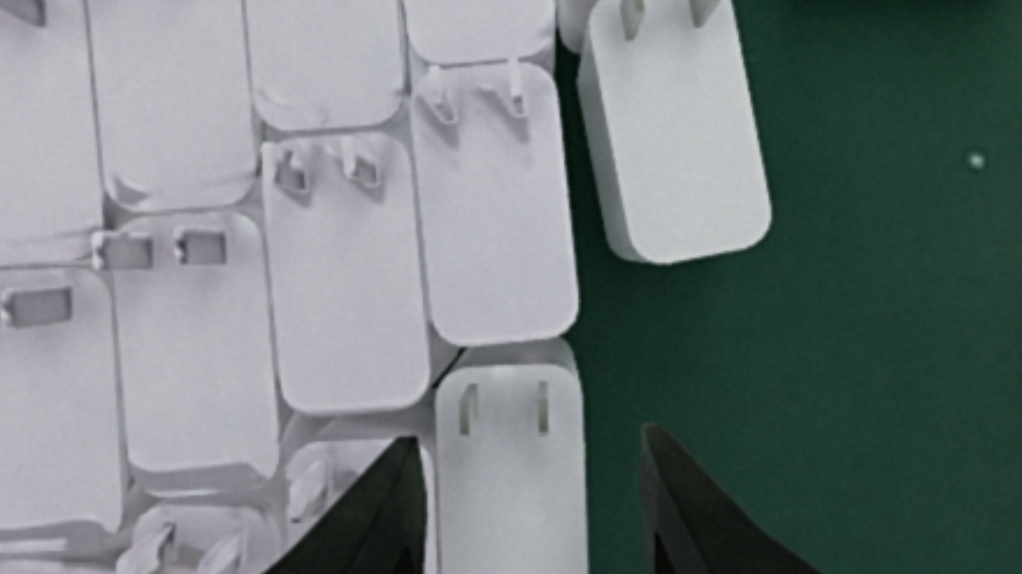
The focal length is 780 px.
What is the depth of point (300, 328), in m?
0.141
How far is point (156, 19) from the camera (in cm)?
13.9
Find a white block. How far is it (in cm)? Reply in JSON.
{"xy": [186, 382], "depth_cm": 14.0}
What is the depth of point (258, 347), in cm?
14.1
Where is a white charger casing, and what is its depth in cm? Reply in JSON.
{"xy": [505, 542], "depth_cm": 14.3}
